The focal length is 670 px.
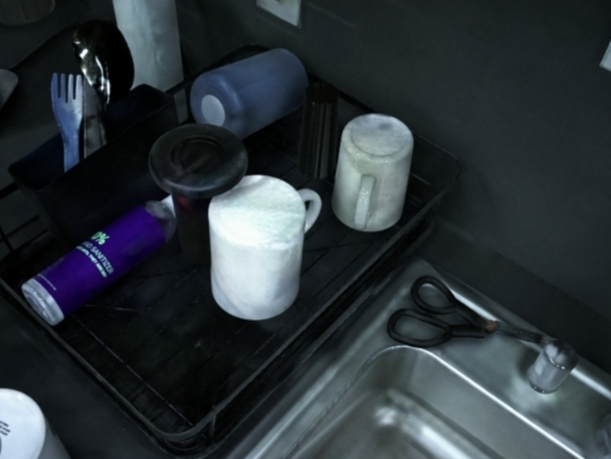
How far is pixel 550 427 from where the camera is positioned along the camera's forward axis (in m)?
0.629

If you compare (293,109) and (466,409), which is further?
(293,109)

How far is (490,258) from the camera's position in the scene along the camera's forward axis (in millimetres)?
758

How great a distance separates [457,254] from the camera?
2.489ft

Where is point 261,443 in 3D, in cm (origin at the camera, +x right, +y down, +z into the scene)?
(-4.0, 19.3, 60.4)

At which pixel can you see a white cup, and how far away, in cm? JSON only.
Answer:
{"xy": [247, 222], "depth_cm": 56.8}

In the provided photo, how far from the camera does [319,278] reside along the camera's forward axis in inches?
28.01

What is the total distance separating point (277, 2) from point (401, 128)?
21.4cm

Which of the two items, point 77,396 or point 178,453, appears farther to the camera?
point 77,396

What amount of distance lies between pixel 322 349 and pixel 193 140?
0.241 meters

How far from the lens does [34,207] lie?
629 millimetres

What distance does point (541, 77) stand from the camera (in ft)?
1.957

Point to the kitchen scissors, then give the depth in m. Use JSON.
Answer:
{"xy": [471, 331], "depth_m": 0.680}

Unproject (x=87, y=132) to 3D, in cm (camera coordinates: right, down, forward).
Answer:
(-21.1, -9.3, 64.7)

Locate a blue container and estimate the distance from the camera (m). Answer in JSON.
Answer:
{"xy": [271, 96], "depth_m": 0.715}

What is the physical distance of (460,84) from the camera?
25.97 inches

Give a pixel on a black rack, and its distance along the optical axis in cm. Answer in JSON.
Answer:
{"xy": [343, 288], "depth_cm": 57.4}

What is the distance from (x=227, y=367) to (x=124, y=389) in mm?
96

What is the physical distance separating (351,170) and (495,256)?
215 mm

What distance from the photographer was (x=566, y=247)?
2.274 ft

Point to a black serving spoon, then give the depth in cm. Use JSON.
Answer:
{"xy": [107, 53], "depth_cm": 62.4}

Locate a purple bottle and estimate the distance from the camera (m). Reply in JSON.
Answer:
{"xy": [43, 288], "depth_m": 0.595}
